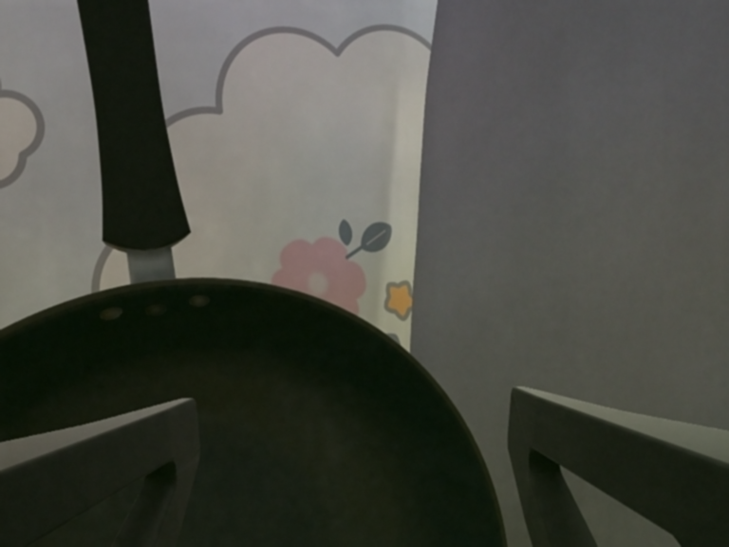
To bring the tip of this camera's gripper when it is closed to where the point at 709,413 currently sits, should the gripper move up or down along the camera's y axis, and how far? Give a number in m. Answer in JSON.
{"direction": "down", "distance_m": 0.034}

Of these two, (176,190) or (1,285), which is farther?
(1,285)

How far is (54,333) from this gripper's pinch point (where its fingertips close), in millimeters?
176

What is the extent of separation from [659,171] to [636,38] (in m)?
0.089

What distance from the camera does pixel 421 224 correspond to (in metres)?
0.558

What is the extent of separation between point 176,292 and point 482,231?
0.889 feet

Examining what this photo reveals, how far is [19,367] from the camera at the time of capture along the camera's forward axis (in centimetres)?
24.2

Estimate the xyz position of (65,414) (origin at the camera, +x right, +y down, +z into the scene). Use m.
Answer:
(-0.149, 0.070, 0.279)

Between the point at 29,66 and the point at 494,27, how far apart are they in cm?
39.3

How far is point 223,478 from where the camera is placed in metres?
0.322

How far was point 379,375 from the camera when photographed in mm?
306

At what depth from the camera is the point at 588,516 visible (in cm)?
31.7

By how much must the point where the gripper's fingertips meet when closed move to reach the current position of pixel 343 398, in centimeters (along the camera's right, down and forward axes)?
(-1.0, 4.1, 20.8)

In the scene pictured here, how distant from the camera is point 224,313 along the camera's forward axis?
28.0 centimetres

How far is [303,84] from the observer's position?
545 mm

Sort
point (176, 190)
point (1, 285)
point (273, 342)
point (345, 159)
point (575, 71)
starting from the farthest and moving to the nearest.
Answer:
point (345, 159) > point (1, 285) > point (575, 71) > point (273, 342) > point (176, 190)

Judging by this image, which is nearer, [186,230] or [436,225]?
[186,230]

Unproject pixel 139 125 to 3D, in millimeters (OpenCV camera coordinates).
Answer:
(-97, -63, 240)

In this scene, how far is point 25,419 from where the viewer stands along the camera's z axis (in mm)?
265

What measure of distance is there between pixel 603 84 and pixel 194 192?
34.1cm

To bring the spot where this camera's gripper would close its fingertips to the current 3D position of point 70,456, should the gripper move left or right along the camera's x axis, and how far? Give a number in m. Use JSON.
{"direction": "left", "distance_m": 0.035}

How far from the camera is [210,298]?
26.4cm

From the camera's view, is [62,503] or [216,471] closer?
[62,503]

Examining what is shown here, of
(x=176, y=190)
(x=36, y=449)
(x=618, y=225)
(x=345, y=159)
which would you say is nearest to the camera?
(x=36, y=449)

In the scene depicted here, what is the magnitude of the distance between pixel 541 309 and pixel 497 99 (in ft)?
0.601

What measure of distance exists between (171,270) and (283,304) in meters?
0.055

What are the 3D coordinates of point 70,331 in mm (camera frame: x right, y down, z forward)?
(-129, 26, 245)
